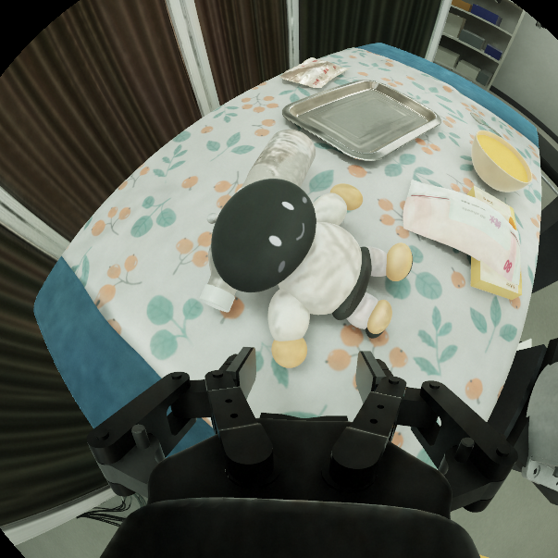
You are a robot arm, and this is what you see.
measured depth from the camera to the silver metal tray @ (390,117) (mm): 357
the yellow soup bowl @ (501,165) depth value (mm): 257
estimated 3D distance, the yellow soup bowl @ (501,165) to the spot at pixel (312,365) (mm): 399
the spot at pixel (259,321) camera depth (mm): 243
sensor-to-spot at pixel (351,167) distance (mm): 313
